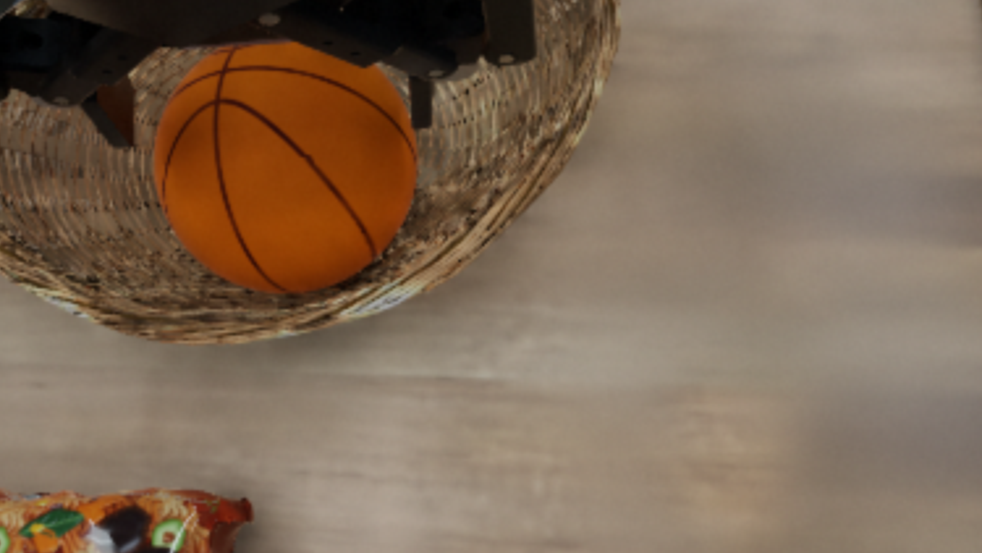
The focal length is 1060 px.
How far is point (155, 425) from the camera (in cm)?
38.0
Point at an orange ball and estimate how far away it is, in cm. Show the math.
Location: (341, 166)
Endpoints: (155, 167), (418, 167)
Size in pixels = 418 − 155 = 263 px
Physical size ≈ 8.5 cm
Distance = focal length × physical size / size in pixels = 1060 × 8.5 / 263 = 34.3 cm
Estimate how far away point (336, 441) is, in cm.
37.4
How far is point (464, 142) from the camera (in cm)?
40.1
